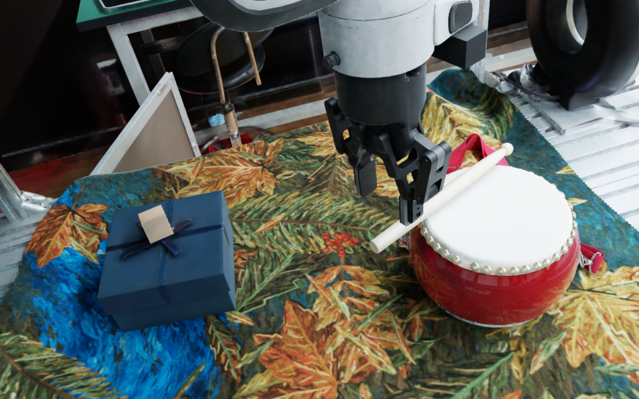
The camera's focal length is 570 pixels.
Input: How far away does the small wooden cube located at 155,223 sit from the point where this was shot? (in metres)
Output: 0.687
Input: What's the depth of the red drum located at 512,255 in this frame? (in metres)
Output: 0.565
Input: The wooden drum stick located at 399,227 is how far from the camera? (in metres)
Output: 0.592
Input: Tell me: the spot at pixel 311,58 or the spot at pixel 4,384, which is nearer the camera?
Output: spot at pixel 4,384
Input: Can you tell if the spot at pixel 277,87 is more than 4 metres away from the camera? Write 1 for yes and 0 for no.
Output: 0
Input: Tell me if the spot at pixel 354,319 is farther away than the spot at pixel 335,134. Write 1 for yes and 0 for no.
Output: 1
